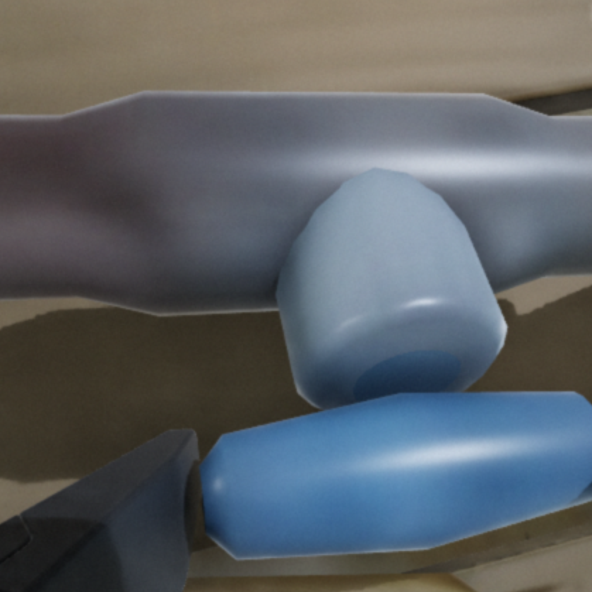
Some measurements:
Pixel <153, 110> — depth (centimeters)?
roughly 10.4 cm

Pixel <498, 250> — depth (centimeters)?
roughly 10.9 cm

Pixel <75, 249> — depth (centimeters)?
roughly 10.3 cm

